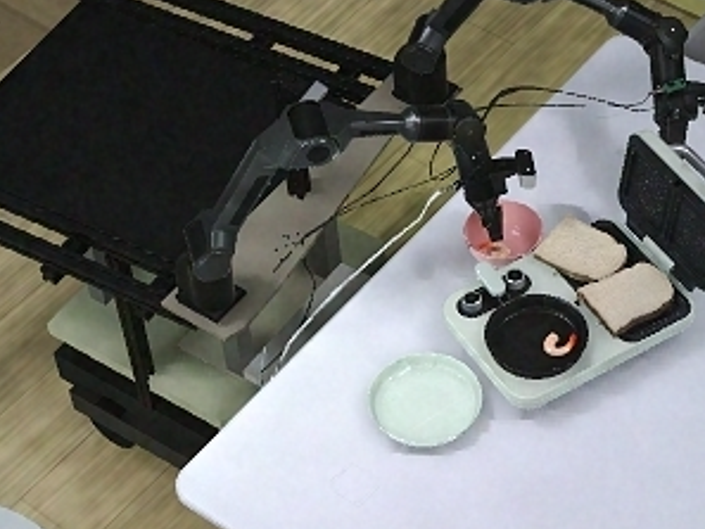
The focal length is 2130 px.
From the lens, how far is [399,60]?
12.403 feet

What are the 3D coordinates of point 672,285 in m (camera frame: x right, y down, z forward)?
(0.515, 0.034, 3.426)

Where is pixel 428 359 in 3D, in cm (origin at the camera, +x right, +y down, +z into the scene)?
(12.2, 15.3, 342.2)

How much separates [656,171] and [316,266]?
3.037 ft

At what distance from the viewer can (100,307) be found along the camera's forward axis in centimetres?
412.9

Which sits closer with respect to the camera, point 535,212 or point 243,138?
point 535,212

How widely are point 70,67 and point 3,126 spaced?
186 millimetres

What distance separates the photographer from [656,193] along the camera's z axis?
342.6cm

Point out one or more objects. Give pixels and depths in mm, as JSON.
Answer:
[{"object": "light green breakfast machine", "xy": [701, 252], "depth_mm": 3367}, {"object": "light green plate", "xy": [447, 390], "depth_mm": 3390}, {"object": "black round frying pan", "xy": [528, 335], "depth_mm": 3392}]

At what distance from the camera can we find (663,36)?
350.0 centimetres

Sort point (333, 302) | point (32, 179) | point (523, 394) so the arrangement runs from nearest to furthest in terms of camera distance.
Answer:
1. point (523, 394)
2. point (32, 179)
3. point (333, 302)

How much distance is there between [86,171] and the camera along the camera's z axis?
382.2 cm

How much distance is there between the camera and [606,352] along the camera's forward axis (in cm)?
334.8

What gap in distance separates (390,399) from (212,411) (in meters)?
0.642

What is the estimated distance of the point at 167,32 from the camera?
159.55 inches

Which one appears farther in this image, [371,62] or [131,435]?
[131,435]

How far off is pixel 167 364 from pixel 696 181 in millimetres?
1170

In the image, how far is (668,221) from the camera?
341.0 centimetres
